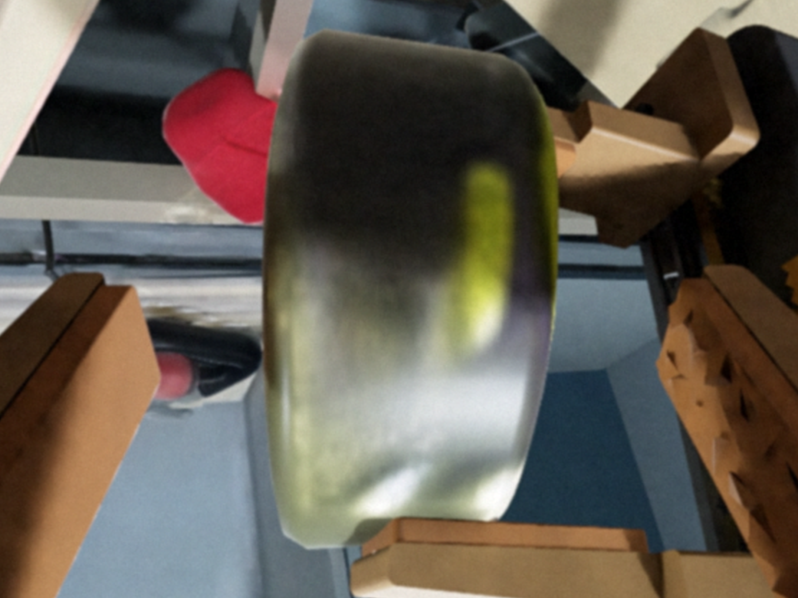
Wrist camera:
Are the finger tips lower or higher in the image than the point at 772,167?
Lower.
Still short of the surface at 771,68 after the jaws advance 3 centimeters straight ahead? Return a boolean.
True
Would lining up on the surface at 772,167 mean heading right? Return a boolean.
True
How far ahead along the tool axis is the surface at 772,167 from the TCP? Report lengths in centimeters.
5.8 centimeters.
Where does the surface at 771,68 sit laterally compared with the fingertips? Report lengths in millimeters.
Right: 70 millimeters.
